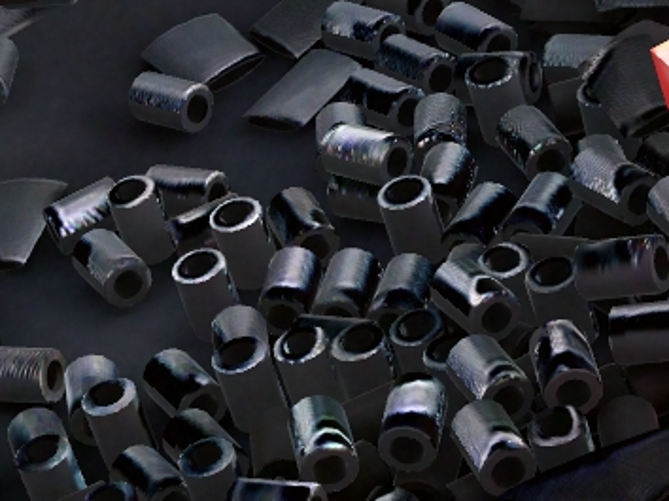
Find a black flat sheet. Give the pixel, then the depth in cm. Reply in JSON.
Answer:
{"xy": [637, 475], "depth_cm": 76.3}

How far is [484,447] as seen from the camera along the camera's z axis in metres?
0.77

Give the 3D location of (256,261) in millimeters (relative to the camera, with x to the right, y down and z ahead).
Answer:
(-18, 3, 874)

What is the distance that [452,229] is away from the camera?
2.807 ft

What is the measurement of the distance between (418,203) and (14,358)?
0.10m

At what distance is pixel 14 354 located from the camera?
863 mm

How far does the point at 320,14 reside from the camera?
3.147ft

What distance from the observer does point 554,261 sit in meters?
0.82

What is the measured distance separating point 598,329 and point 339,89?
5.29 inches

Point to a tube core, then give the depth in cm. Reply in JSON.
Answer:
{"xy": [467, 305], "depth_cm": 81.3}

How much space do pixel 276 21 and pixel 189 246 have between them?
98 millimetres

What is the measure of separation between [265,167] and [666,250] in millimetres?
146

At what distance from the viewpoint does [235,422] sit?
0.84m

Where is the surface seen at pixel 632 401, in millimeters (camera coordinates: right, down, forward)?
(63, 32, 790)

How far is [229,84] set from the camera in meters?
0.95

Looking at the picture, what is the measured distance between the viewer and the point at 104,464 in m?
0.84

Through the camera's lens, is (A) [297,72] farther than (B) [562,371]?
Yes

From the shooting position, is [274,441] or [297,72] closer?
[274,441]
